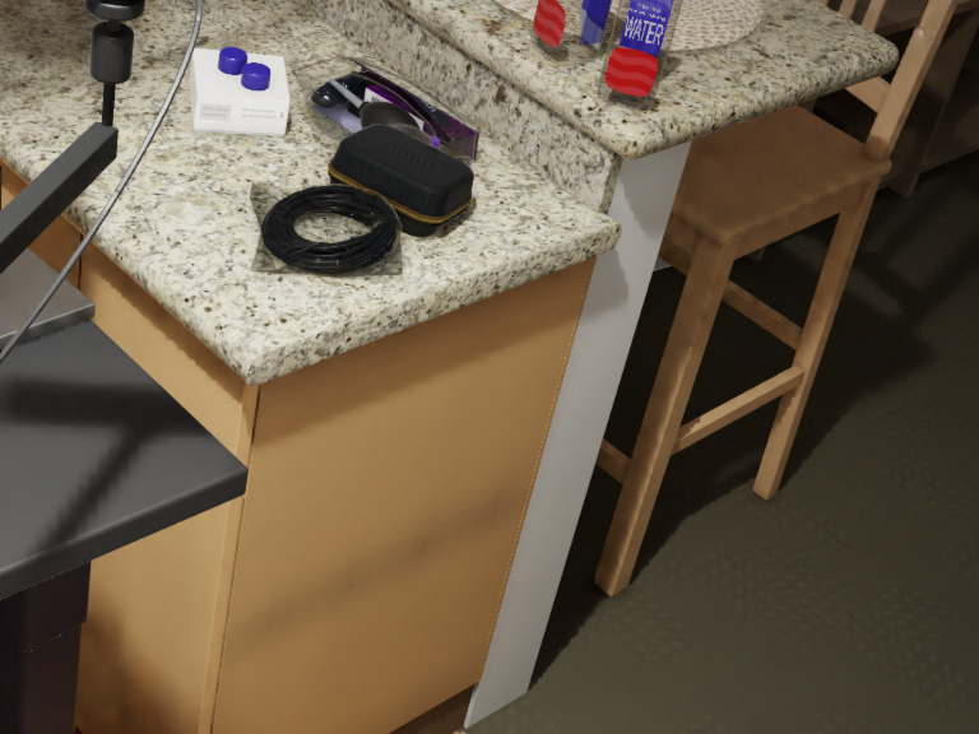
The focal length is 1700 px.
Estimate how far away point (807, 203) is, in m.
2.32
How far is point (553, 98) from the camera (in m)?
1.80
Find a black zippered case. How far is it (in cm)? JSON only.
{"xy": [436, 193], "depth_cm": 168.5}
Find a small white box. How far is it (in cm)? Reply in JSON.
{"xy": [268, 112], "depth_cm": 180.0}
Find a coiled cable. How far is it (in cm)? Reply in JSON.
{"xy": [337, 233], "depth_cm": 165.0}
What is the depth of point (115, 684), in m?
1.97
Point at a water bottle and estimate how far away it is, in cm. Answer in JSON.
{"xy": [652, 21], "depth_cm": 171.1}
